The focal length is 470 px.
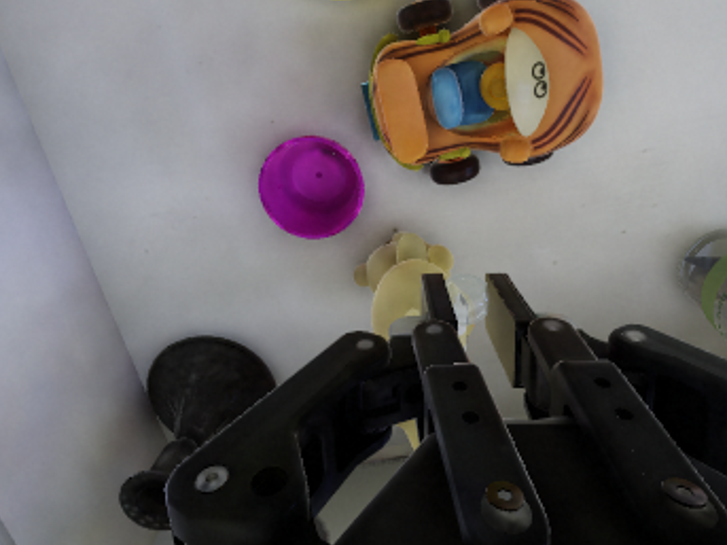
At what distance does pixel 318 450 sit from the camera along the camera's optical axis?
4.25 inches

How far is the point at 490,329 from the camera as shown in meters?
0.166

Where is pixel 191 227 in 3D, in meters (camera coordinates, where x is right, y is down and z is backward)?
(-0.111, -0.034, -0.313)

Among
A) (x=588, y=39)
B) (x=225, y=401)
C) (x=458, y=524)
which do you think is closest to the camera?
(x=458, y=524)

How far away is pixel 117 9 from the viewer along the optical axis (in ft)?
0.835

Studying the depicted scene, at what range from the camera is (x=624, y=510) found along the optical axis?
7.8 cm

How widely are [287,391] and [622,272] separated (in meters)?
0.278

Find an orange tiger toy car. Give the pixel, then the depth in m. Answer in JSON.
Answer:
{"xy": [547, 68], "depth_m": 0.202}

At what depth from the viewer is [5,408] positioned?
25.9 centimetres

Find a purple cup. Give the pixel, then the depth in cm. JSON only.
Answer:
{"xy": [327, 172], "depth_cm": 28.8}

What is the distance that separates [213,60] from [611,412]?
0.267m

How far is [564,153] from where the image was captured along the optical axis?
0.278 m

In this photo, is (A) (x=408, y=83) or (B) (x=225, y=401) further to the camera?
(B) (x=225, y=401)

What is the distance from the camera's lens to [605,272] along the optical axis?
1.022ft

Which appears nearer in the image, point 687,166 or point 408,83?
point 408,83

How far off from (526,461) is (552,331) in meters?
0.043

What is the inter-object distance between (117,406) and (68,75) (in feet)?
0.709

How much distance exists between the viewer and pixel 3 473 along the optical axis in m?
0.256

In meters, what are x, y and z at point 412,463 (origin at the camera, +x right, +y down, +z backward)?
(0.009, 0.032, -0.091)
